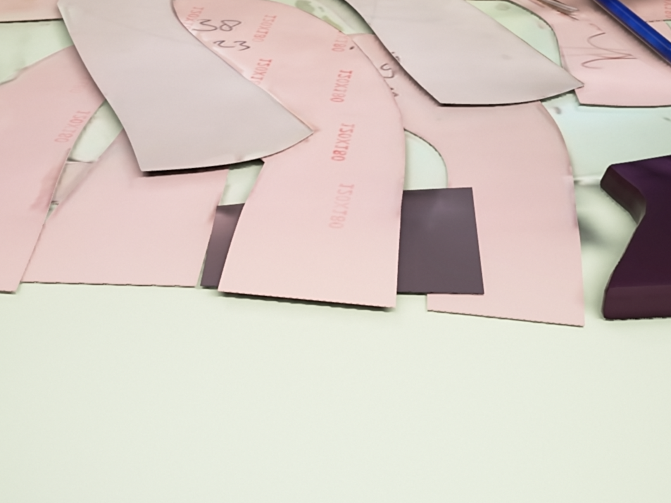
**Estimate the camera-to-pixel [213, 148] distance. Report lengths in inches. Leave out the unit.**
21.0

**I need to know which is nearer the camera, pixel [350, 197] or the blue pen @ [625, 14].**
pixel [350, 197]

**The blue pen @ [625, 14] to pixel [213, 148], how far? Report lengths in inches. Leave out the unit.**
9.2

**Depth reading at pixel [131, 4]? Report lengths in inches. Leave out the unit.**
25.9

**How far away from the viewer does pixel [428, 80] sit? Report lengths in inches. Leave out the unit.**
23.4

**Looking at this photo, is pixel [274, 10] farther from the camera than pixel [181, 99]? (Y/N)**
Y

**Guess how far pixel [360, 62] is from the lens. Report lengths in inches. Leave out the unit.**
24.0

